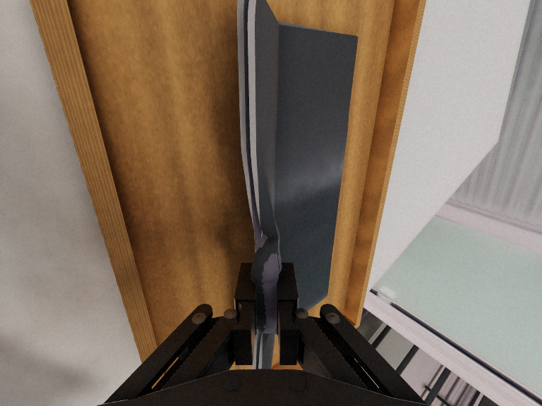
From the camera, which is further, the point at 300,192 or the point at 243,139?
the point at 300,192

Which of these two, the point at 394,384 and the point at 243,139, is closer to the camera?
the point at 394,384

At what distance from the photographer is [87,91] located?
8.0cm

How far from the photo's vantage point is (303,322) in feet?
0.278

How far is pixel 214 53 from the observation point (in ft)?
0.377

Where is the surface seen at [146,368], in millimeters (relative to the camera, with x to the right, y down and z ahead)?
(-34, 45, 71)

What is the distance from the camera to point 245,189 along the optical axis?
150mm

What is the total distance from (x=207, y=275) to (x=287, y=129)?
9.8 cm

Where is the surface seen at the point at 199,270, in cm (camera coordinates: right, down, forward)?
(-4.1, 3.9, 15.0)

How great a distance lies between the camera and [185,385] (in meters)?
0.063

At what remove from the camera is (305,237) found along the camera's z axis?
0.639 feet

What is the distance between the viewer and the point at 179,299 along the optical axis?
149 millimetres

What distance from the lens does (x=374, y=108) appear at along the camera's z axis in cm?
19.8

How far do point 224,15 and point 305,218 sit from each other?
0.127 meters

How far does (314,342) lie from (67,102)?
103mm

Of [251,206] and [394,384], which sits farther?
[251,206]

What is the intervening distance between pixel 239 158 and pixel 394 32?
0.141 metres
